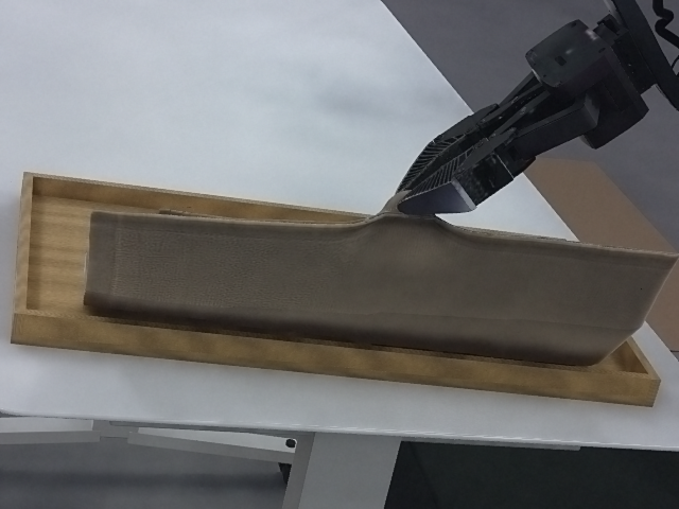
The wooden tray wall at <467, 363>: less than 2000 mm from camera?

Yes

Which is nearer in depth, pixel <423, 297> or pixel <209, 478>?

Pixel <423, 297> is closer.

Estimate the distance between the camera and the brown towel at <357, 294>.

It's roughly 1088 mm from the lens.

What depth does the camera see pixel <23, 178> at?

I'd estimate 1303 mm.

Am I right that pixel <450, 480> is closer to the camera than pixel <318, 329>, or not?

No

